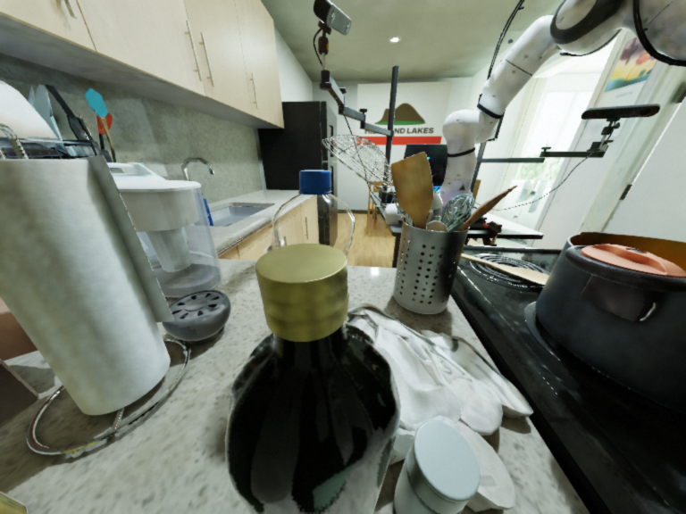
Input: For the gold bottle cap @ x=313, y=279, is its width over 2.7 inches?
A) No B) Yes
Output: A)
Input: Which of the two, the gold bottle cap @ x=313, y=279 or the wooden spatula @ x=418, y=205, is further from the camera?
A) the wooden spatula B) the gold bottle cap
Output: A)
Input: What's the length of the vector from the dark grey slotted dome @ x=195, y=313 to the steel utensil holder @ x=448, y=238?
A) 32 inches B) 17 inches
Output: B)
